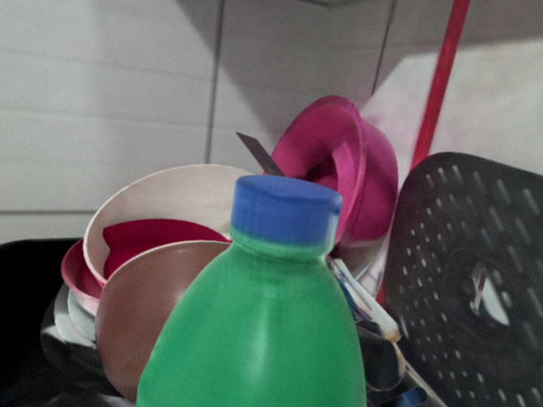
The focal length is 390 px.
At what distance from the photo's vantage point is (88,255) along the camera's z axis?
35.9 cm

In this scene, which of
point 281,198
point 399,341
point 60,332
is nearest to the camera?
point 281,198

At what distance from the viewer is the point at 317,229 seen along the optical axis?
0.112 meters

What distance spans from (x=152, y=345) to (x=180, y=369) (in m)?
0.127

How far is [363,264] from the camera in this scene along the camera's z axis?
1.309 ft

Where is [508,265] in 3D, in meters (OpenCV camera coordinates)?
(0.174, 0.046, 0.286)

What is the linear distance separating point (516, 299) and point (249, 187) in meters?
0.258

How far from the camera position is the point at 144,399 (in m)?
0.122

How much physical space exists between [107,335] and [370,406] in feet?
0.974

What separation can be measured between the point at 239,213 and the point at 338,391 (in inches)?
2.27

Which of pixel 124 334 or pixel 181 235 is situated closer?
pixel 124 334

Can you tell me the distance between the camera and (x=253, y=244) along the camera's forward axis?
4.46 inches

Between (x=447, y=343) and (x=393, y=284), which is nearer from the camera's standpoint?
(x=447, y=343)

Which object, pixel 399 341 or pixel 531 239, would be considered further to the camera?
pixel 399 341

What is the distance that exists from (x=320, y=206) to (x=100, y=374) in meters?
0.285

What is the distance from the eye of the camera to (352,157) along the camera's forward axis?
1.654ft

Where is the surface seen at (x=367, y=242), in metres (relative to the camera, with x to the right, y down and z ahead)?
(0.095, 0.039, 0.386)

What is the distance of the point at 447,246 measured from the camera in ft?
1.112

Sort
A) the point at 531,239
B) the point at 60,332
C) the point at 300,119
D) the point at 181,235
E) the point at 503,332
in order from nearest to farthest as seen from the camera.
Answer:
the point at 531,239 < the point at 503,332 < the point at 60,332 < the point at 181,235 < the point at 300,119

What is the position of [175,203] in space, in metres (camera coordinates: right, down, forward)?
(-0.116, 0.000, 0.477)

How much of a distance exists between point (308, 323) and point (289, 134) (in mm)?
460

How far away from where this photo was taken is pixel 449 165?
1.100ft

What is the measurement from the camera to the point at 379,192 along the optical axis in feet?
1.255
